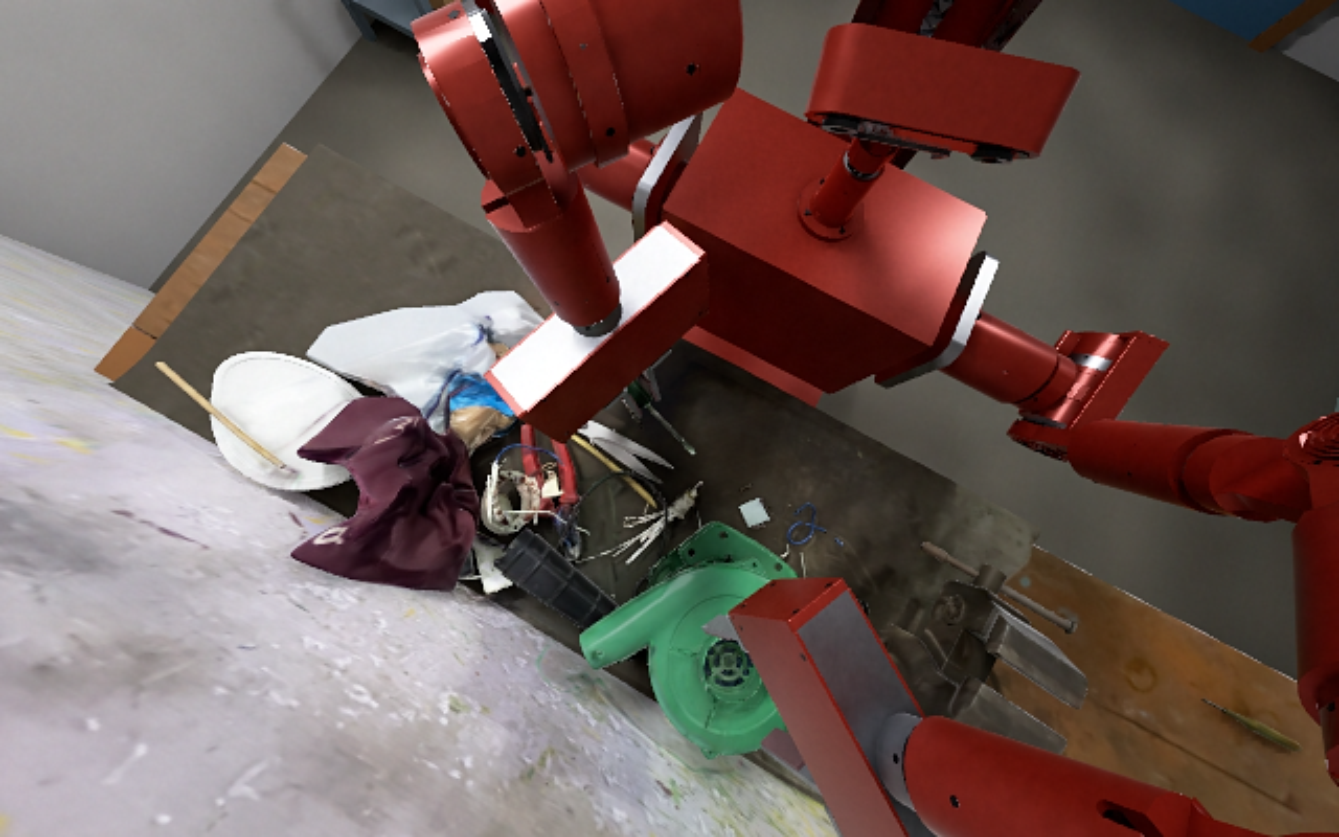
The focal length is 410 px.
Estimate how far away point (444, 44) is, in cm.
11.7
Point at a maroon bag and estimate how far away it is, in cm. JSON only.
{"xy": [434, 494], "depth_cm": 47.0}
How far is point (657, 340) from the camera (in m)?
0.311
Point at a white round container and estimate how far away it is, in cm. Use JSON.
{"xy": [277, 423], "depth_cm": 50.8}
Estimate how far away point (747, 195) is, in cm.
41.8
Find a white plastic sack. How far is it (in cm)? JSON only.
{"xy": [432, 348], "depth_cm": 51.9}
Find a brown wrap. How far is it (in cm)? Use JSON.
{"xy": [469, 421], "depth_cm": 53.0}
